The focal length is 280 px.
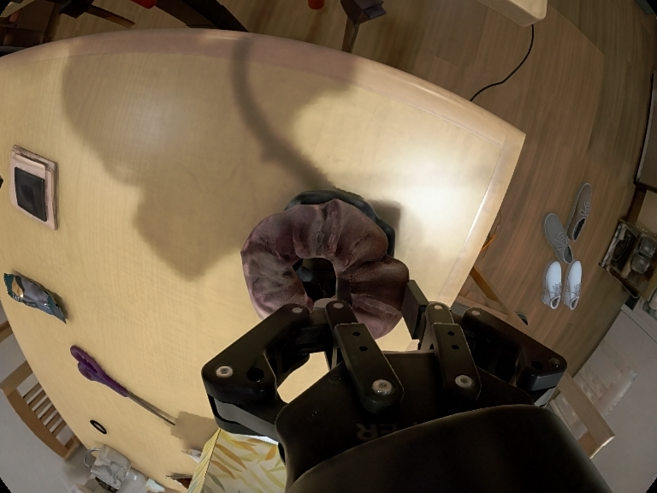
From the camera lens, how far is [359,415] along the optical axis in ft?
0.216

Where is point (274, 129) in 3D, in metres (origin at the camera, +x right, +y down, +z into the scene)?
(-0.036, -0.078, 0.171)

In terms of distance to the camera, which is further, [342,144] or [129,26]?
[129,26]

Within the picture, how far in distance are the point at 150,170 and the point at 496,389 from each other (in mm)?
249

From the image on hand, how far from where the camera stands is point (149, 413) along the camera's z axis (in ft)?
1.058

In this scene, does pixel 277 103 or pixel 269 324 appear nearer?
pixel 269 324

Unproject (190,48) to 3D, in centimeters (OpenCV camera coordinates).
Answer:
(-10.0, -14.3, 14.6)

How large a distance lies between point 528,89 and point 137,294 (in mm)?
1288

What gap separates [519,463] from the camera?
2.4cm

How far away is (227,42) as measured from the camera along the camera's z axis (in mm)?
146

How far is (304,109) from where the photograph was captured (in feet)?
0.542

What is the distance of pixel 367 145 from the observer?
17.4 centimetres

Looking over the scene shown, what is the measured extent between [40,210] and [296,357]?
12.51 inches

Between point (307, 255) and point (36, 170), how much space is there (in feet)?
1.019

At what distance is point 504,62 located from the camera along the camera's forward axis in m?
0.730

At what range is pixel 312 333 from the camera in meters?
0.117

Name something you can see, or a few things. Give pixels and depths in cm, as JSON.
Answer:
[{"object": "snack bar wrapper", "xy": [26, 288], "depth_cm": 22.4}, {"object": "lace-up shoe", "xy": [577, 217], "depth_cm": 89.1}, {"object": "flat rectangular slab", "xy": [24, 180], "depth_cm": 16.5}, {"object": "purple scissors", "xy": [91, 365], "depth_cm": 28.4}]

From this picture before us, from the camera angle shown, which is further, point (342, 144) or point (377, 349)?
point (342, 144)
